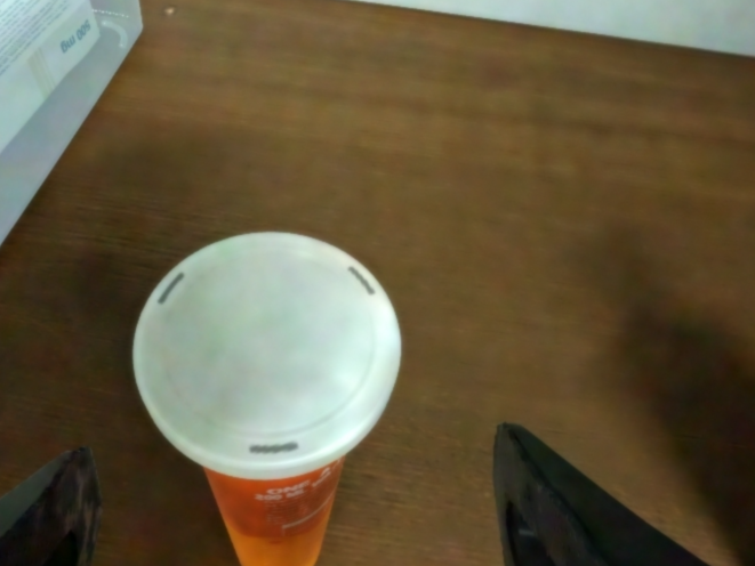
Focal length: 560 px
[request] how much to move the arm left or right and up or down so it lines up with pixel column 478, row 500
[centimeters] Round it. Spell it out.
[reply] right by six centimetres, down by eight centimetres
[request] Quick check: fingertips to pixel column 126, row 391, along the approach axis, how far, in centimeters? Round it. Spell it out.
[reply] eleven centimetres
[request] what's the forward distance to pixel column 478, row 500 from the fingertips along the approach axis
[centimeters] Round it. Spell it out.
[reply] seven centimetres
